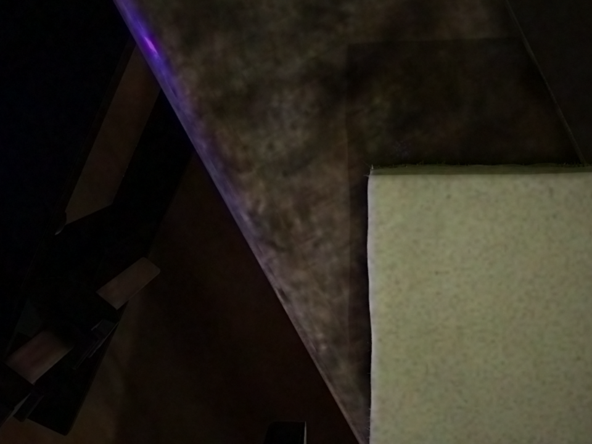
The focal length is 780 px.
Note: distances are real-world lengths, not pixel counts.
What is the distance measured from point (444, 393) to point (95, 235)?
2.248ft

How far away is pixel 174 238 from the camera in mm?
1109

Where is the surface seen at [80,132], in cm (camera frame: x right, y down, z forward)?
(-9.4, -3.9, 34.4)

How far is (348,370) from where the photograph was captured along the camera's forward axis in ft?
0.746

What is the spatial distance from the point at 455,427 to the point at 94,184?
0.966 m

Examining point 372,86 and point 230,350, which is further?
point 230,350

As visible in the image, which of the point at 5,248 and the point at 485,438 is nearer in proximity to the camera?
the point at 485,438

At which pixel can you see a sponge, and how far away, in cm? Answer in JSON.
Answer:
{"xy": [504, 282], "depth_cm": 19.5}

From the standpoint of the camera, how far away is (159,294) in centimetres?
112.5

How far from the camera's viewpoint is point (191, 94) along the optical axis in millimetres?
218

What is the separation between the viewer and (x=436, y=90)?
0.211 metres

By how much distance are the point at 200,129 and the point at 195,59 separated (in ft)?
0.064

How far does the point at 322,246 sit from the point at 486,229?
0.161 feet

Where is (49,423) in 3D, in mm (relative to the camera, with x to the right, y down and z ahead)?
(-340, 279, 1091)

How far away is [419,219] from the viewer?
0.195 metres

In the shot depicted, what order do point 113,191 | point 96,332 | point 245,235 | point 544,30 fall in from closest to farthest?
1. point 245,235
2. point 544,30
3. point 96,332
4. point 113,191

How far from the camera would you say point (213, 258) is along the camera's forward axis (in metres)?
1.108

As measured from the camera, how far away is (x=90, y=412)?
1.166 meters
